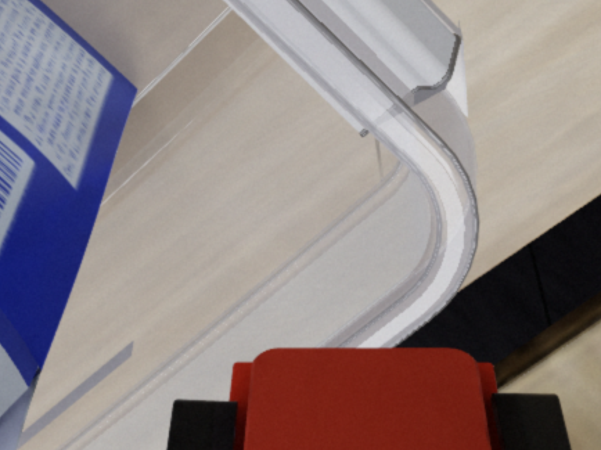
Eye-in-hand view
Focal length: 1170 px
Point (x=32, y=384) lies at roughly 9.6 inches from the camera.
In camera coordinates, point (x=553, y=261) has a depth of 55.4 inches.
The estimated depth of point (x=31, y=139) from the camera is 11.2 inches.
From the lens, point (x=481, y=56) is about 13.9 inches away.
